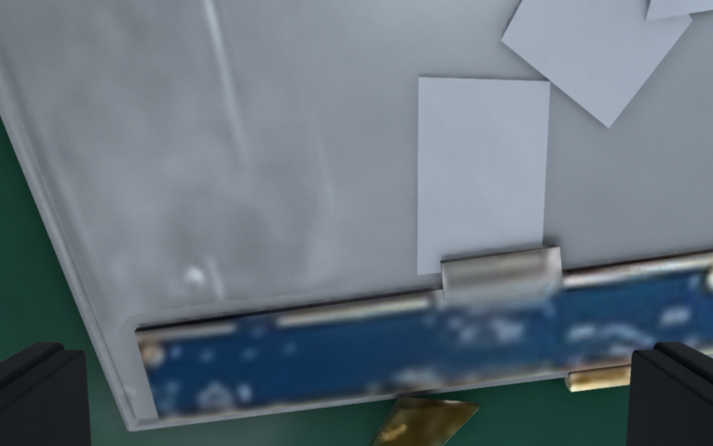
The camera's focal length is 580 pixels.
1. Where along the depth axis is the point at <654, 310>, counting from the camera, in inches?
7.1 in
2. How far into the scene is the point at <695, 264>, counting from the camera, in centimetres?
17.5 cm
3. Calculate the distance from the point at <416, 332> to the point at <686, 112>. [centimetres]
9.9 cm
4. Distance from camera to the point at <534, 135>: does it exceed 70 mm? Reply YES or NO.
YES
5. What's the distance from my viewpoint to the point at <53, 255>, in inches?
7.3 in
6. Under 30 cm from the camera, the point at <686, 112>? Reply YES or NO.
YES
